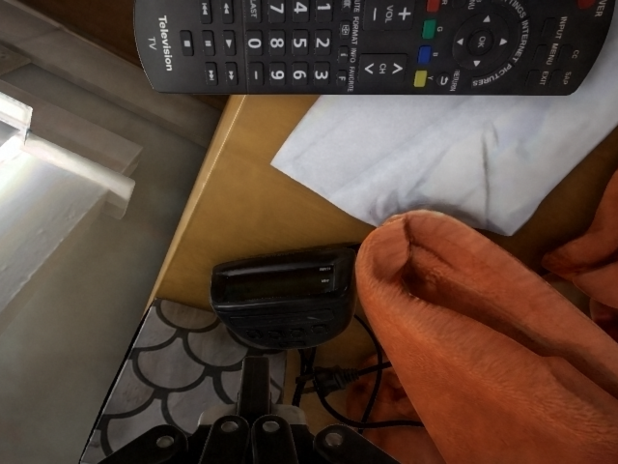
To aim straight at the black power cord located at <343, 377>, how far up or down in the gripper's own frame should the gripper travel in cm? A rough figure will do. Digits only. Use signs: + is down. 9
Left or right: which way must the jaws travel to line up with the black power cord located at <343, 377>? right
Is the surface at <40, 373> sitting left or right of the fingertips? left
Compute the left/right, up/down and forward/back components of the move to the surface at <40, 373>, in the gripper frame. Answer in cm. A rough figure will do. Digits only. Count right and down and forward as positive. -22, 14, 22
